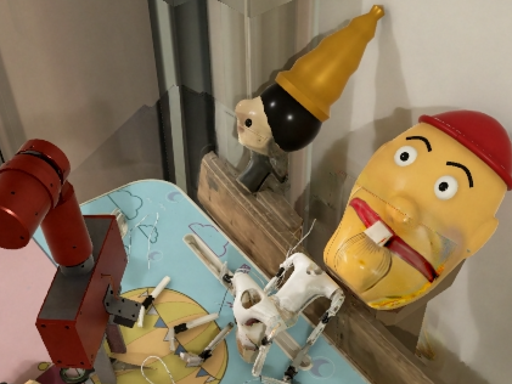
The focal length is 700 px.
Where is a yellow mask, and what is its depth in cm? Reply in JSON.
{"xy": [400, 259], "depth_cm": 80.0}
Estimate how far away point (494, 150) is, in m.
0.78
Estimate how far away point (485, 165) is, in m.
0.78
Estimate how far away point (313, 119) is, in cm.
93.0
